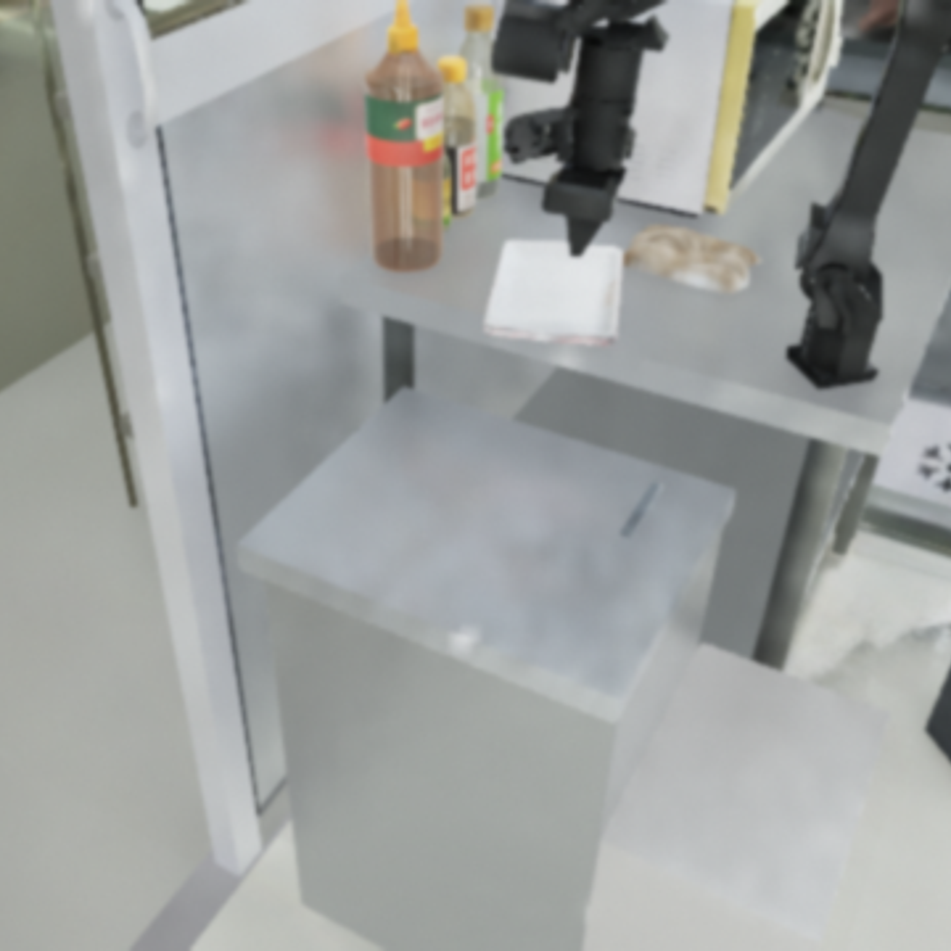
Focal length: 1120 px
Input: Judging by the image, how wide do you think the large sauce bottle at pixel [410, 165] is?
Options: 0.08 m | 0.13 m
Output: 0.08 m
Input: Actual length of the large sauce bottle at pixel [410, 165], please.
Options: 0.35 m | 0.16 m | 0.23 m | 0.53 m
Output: 0.23 m
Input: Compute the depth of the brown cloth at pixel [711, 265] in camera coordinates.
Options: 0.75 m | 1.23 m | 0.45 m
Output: 1.23 m
